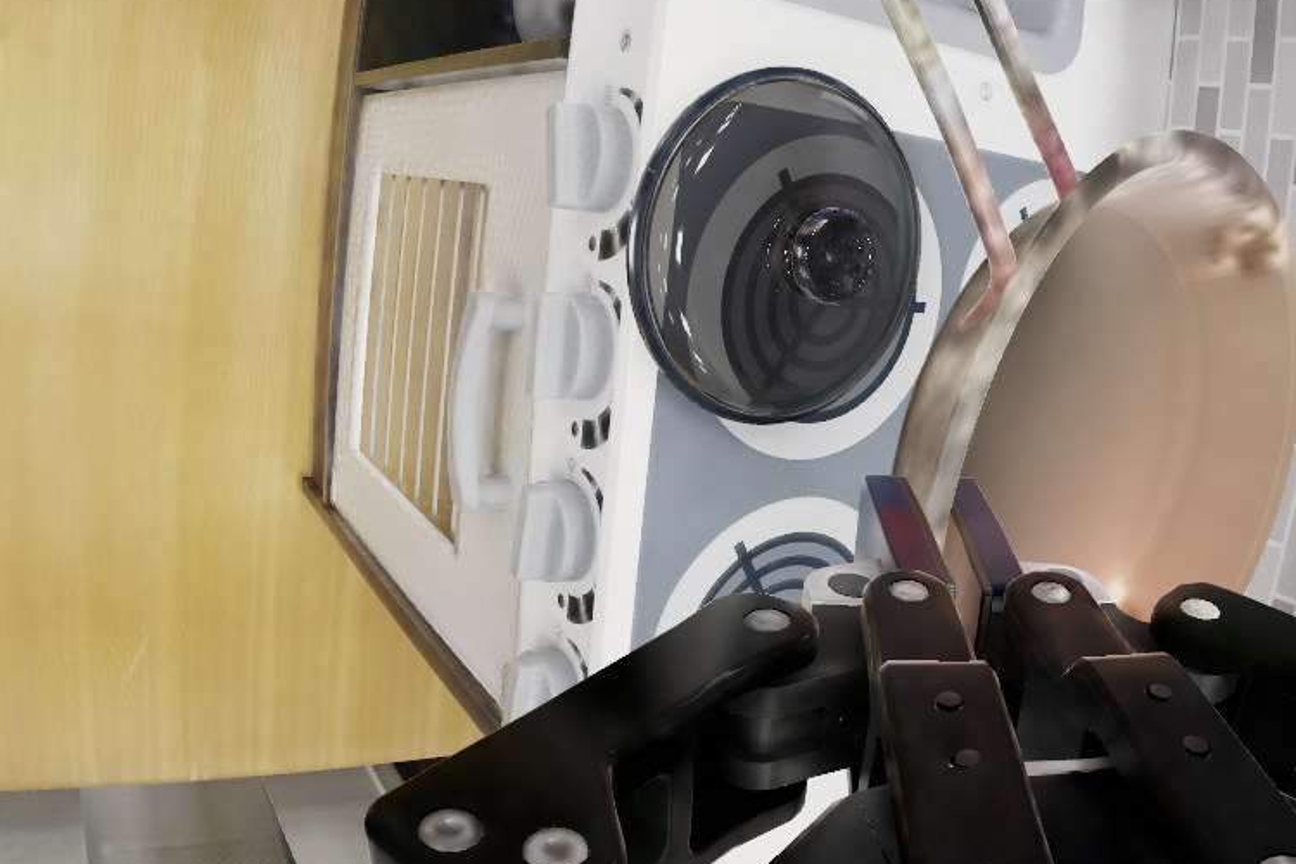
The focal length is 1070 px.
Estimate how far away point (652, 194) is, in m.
0.33
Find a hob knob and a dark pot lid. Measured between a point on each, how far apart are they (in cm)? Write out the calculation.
Hob knob: at (590, 144), depth ≈ 37.5 cm
Dark pot lid: at (736, 180), depth ≈ 32.9 cm
Gap in the image plane ≈ 5.6 cm
Depth gap = 37.5 - 32.9 = 4.6 cm
Total distance = √(gap in the image plane² + depth gap²) = √(5.6² + 4.6²) = 7.2 cm
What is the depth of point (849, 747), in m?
0.12
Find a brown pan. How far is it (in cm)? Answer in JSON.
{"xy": [1113, 375], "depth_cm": 21.7}
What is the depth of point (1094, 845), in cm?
8.6
